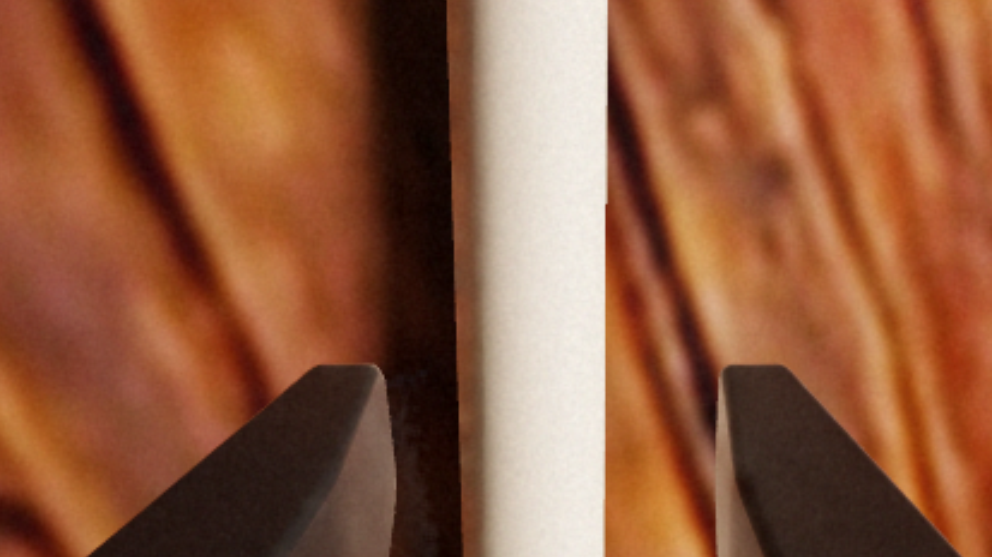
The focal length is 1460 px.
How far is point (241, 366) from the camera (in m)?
0.14
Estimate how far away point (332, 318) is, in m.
0.15
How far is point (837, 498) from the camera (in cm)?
7.3
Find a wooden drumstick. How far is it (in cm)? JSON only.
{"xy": [510, 310], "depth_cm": 13.4}
